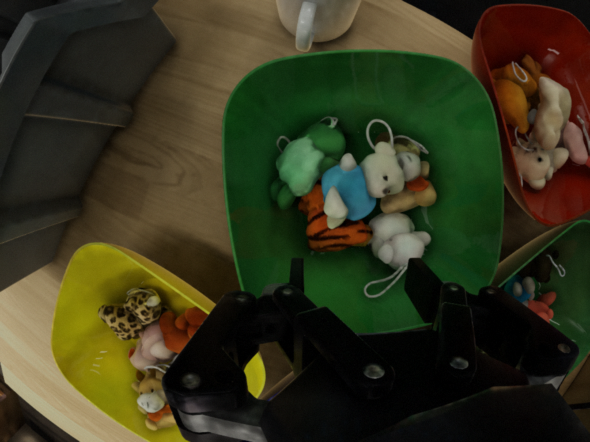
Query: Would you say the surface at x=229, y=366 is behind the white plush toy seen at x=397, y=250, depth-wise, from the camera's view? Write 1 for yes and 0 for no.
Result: 0
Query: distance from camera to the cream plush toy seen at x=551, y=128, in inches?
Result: I'd estimate 7.2 inches.
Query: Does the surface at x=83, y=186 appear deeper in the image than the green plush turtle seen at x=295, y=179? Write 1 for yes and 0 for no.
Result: 1
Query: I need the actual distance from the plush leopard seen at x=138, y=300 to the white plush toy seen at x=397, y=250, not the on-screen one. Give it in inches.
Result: My estimate is 9.5 inches.
